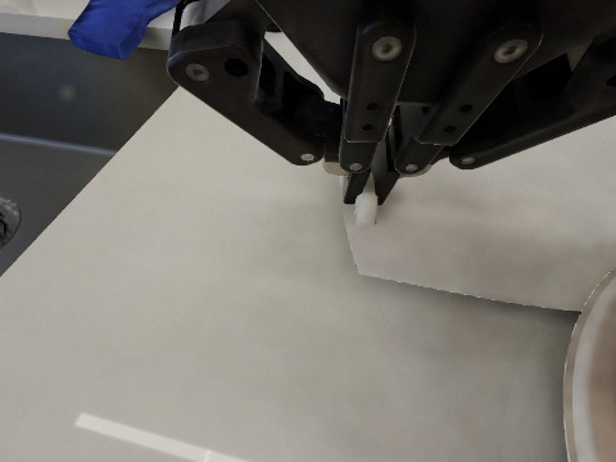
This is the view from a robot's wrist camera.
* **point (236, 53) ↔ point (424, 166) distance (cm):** 7.8
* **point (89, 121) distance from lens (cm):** 42.1
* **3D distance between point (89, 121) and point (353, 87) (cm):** 45.6
